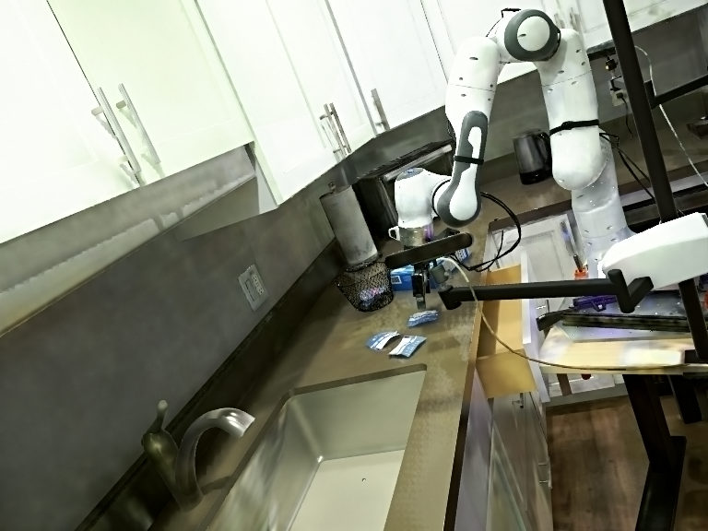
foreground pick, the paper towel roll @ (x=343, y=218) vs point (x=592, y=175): point (x=592, y=175)
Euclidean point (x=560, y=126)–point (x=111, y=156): 1.0 metres
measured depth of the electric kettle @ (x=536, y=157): 2.3 metres
